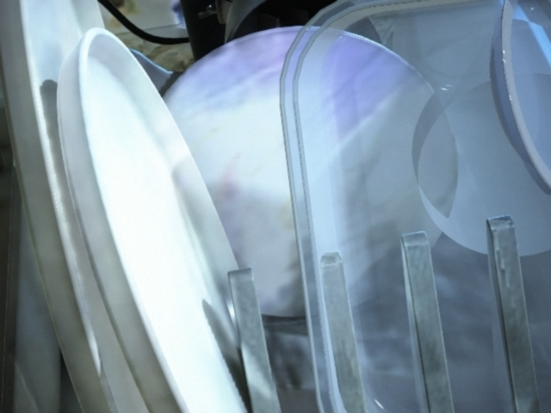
From the viewpoint of this photo, the point at <281, 31> is 76.2 cm away.
As for the point at <75, 122> and the point at <276, 195>, the farther away is the point at <276, 195>.
The range from the camera to the point at <235, 350> is 73.6 cm.
The point at <264, 327> is at a depth of 83.4 cm.
The point at <515, 333> lies at roughly 70.9 cm from the camera.
Along the camera's viewing axis, the point at <163, 364> is 54.8 cm out.
A straight line from the point at <163, 364> to the point at <281, 31> would be 25.5 cm long.
